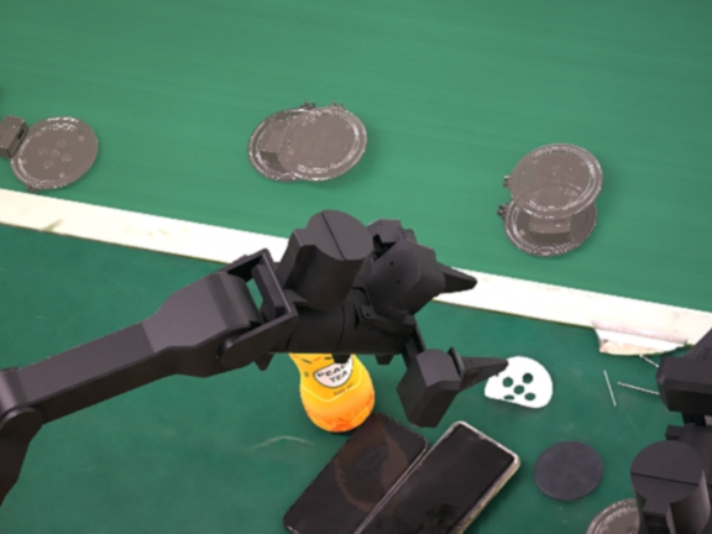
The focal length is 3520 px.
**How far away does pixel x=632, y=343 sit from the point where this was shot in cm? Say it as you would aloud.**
three hundred twenty-nine centimetres

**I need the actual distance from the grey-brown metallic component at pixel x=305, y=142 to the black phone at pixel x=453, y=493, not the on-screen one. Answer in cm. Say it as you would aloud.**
forty-five centimetres

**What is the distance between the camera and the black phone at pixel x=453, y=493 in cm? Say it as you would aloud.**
three hundred twenty-two centimetres

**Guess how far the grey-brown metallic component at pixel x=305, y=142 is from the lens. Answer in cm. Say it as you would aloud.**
three hundred forty-nine centimetres

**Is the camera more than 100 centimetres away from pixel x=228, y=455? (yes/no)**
yes

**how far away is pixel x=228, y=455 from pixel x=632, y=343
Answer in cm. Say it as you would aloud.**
thirty-nine centimetres

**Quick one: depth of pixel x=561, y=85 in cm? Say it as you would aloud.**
three hundred fifty centimetres

